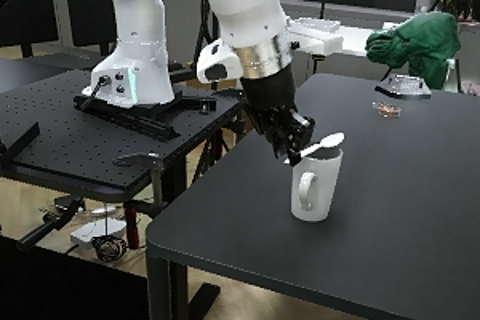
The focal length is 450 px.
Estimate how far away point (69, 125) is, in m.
1.076
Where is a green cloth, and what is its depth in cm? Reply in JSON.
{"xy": [407, 40], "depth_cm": 227.3}
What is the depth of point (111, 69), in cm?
105.5
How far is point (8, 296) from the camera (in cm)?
142.6
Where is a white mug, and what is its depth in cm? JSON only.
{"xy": [309, 180], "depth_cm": 74.2}
